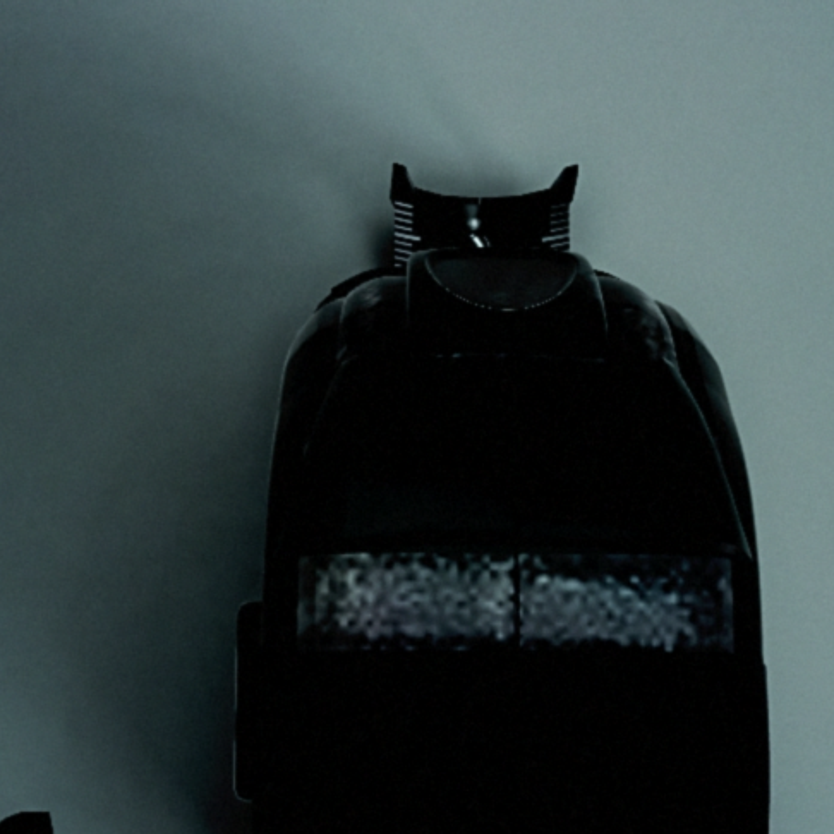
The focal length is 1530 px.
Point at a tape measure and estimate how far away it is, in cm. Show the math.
Position in the image: (474, 450)
Endpoints: (262, 575), (760, 575)
Span in pixels = 760 - 262 = 498 px
Real span ~ 4.0 cm
Depth = focal length * real span / span in pixels = 1530 * 4.0 / 498 = 12.3 cm
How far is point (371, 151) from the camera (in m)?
0.208
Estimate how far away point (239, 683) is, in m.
0.137
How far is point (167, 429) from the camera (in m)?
0.204
